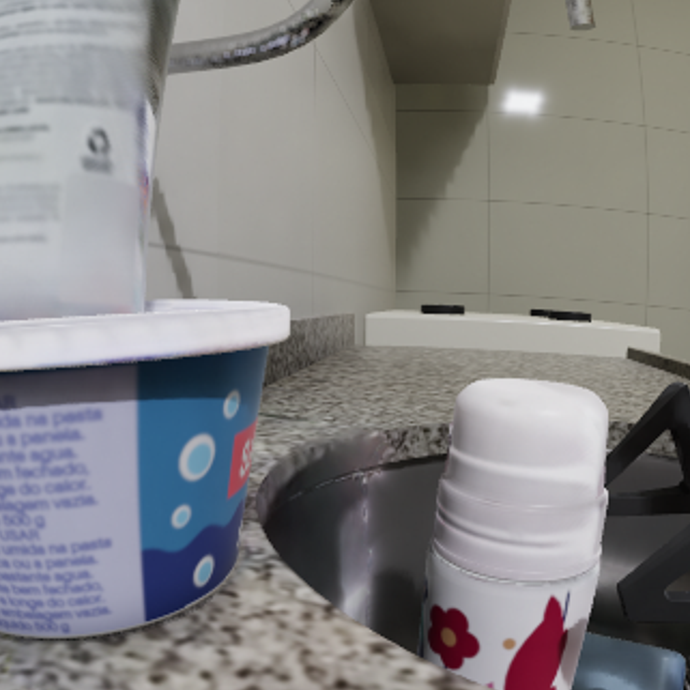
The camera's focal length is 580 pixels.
<question>Any idea how far the spot at [480, 22] is from the spot at [9, 476] (cm)?</question>
<answer>Roughly 164.0 centimeters.</answer>
<question>hey which is further back, the spot at [274, 456] or the spot at [480, 22]</question>
<answer>Farther: the spot at [480, 22]</answer>
<question>What depth would a depth sensor at the camera report for the spot at [130, 491] (cm)?</question>
<answer>10.8 centimeters from the camera.</answer>
<question>Judge whether the spot at [125, 418] lies more than 6 centimeters away from the camera. Write 1 for yes and 0 for no.</question>
<answer>1</answer>
<question>Do you think the spot at [607, 602] or the spot at [523, 572] is closer to the camera?</question>
<answer>It looks like the spot at [523, 572] is nearer.</answer>
<question>Distance of the spot at [9, 476] from the lens (cm)?</question>
<answer>I'd say 9.7 centimeters.</answer>
<question>Estimate, in the real 3D scene, the distance from the spot at [274, 456] to the spot at [130, 491]. Give it in cm.</question>
<answer>About 16.9 centimeters, straight-line.</answer>
